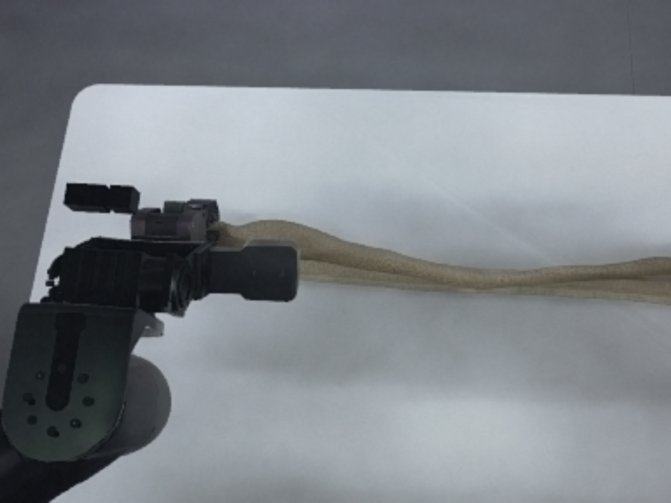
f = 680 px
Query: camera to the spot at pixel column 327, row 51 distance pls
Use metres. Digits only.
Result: 2.00
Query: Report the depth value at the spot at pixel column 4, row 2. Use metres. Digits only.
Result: 2.14
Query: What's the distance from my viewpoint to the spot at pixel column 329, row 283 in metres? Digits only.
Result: 0.91
